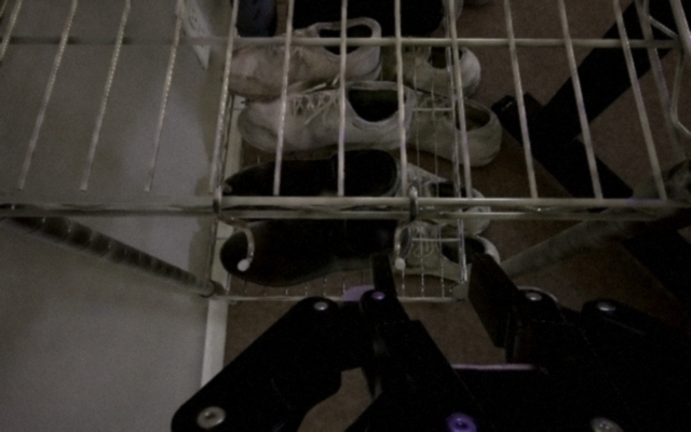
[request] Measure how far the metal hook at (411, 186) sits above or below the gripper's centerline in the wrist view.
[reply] up: 3.7 cm
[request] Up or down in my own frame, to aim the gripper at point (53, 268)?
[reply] down
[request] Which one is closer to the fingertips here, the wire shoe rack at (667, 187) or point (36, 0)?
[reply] the wire shoe rack at (667, 187)
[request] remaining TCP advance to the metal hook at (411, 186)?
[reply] 1.9 cm
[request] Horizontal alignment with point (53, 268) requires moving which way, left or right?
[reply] left
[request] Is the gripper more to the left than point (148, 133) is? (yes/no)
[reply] no
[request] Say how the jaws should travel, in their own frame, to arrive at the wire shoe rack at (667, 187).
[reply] right: 11.9 cm, up: 3.4 cm, forward: 3.0 cm
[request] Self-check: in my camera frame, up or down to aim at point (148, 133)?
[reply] up
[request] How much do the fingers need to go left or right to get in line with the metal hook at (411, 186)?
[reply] left: 0.5 cm
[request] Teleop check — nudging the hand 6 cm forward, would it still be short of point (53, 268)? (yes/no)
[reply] yes
